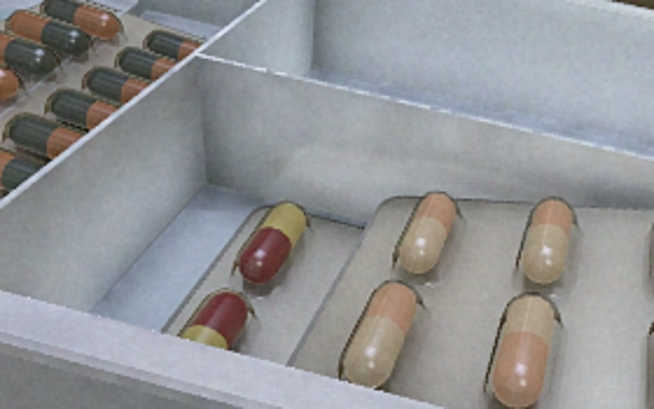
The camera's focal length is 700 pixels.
Less than 9 centimeters from the camera: is that where the point at [379, 211] is?

nope

Quick check: how far is the point at [379, 211] from the point at [456, 365]?

My estimate is 4.5 centimeters.

which of the point at [465, 391] and the point at [297, 162] does the camera see from farther away

The point at [297, 162] is farther.

How far off is the point at [517, 211] from the point at [64, 330]?

The distance is about 8.1 centimeters.

What's the z-distance of the point at [456, 365] from the camera?

The camera is 9.8 centimeters from the point at [456, 365].

Give me the direct distance from the point at [580, 274] to the point at [465, 391].

About 3.0 centimeters apart.

How far is the point at [517, 211] from me, looking through this camera?

It's about 12.7 centimeters away.

From where this photo was taken, how far away is the point at [580, 274]?

It's about 10.8 centimeters away.

